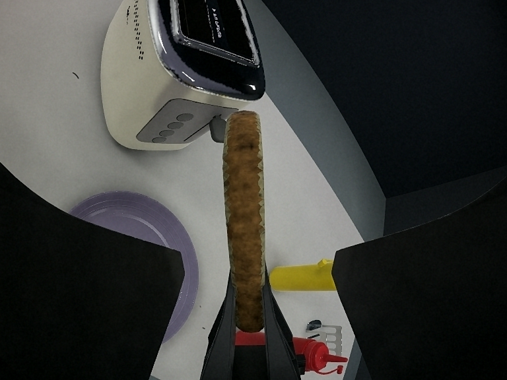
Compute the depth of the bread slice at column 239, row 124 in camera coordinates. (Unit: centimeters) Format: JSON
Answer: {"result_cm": 14.4}
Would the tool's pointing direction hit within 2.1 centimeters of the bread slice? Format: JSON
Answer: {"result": false}
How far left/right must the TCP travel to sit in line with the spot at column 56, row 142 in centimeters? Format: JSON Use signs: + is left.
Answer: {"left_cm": 24.6}
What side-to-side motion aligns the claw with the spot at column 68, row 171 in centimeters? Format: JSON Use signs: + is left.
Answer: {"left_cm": 22.7}
